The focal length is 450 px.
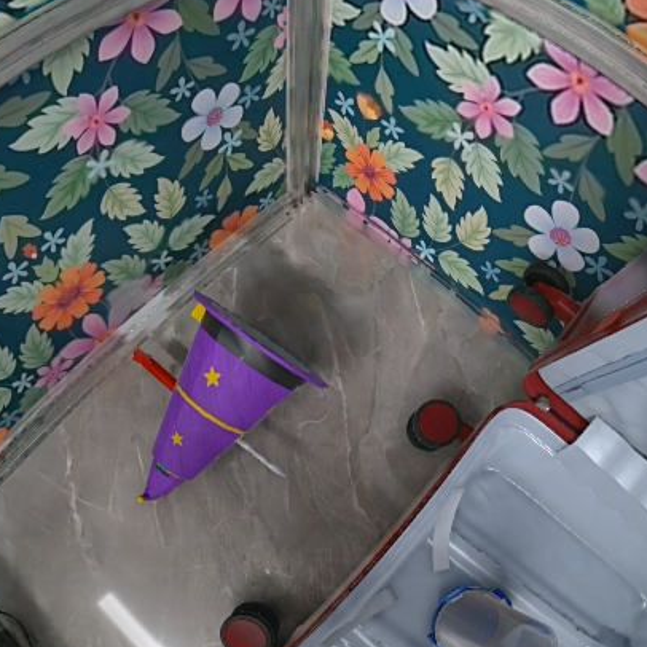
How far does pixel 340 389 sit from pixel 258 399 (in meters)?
0.136

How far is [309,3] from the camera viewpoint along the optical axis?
0.397 m

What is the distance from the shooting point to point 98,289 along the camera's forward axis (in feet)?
1.698

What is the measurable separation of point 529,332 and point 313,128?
1.308ft

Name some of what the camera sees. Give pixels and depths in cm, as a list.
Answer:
- clear container (477,623): 32.0 cm
- purple cone (219,357): 40.9 cm

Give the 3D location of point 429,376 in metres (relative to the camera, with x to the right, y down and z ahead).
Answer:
(0.130, 0.065, 0.544)

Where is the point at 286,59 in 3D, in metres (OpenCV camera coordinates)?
(-0.043, -0.320, 0.484)

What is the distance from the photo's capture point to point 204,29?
1.209ft

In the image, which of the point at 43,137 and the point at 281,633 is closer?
the point at 43,137

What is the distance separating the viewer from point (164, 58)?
36.2 centimetres

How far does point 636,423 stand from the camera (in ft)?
1.141

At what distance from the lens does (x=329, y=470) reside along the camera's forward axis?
0.491 metres

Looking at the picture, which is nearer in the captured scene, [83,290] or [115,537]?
[115,537]

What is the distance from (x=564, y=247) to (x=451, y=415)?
0.720 feet

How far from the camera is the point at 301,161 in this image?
0.619 meters

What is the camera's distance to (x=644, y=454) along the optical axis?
372 millimetres

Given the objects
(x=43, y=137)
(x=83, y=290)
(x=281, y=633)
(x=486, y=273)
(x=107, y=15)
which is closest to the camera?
(x=107, y=15)

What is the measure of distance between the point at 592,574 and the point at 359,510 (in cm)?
30.6
